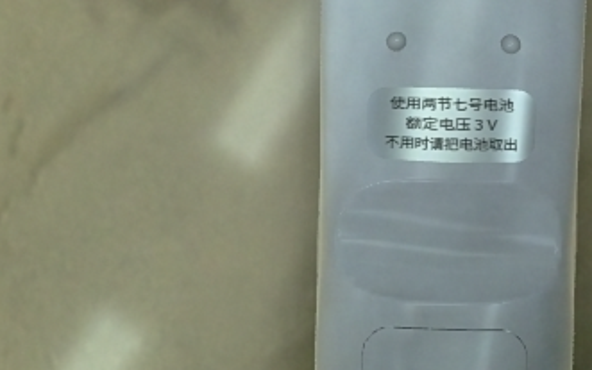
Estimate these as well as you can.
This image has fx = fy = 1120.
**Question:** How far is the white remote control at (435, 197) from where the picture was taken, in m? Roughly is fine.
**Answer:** About 0.18 meters from the camera.

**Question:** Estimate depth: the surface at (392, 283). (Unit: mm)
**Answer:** Maybe 186 millimeters.

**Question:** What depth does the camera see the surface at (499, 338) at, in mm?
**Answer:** I'd say 183 millimeters.

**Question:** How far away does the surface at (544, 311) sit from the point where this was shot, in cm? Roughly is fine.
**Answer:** Close to 18 centimeters.

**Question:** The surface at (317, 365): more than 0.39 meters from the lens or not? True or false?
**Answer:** False

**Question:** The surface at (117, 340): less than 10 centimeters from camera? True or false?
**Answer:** False

